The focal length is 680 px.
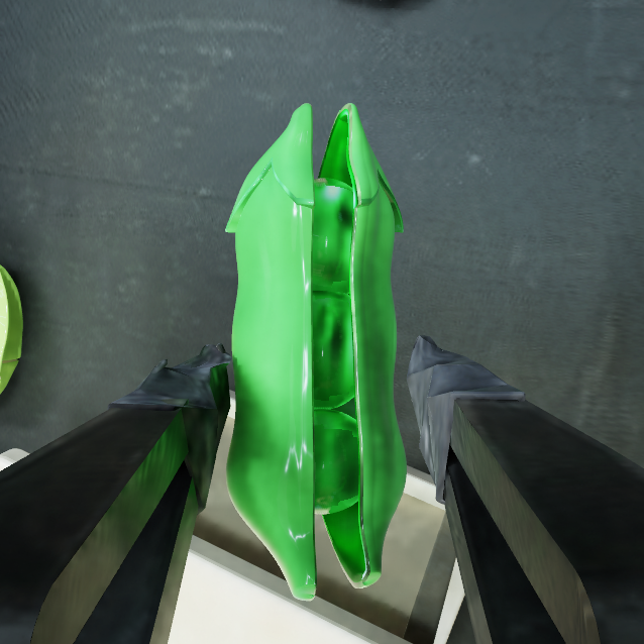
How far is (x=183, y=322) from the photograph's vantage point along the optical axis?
12.26 inches

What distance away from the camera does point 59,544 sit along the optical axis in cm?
7.4

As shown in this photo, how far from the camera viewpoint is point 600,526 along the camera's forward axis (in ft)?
0.243

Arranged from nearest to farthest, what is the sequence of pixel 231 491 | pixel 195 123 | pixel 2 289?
pixel 231 491 → pixel 195 123 → pixel 2 289

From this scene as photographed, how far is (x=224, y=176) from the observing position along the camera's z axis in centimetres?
29.2

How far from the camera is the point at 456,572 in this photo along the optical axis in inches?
11.01

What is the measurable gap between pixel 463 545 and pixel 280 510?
0.103ft

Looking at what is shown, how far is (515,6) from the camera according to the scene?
242 millimetres

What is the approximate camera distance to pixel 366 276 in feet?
0.432

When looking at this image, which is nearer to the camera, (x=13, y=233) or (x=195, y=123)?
(x=195, y=123)

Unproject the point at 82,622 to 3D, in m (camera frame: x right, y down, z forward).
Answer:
(-0.026, 0.032, 0.076)

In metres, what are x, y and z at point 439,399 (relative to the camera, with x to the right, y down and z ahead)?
(0.019, 0.013, 0.114)

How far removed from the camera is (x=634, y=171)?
0.789 feet

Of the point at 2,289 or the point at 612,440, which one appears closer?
the point at 612,440

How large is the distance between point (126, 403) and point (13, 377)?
0.889ft

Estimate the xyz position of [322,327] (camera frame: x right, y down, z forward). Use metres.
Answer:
(0.000, 0.001, 0.129)

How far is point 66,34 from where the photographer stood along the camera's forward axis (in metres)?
0.304

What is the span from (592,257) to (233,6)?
0.175 m

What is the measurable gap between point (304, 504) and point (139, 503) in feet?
0.117

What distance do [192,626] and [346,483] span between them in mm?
104

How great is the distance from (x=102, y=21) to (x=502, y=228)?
7.74 inches

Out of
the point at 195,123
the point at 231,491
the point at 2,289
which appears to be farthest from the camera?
the point at 2,289

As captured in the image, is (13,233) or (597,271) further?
(13,233)
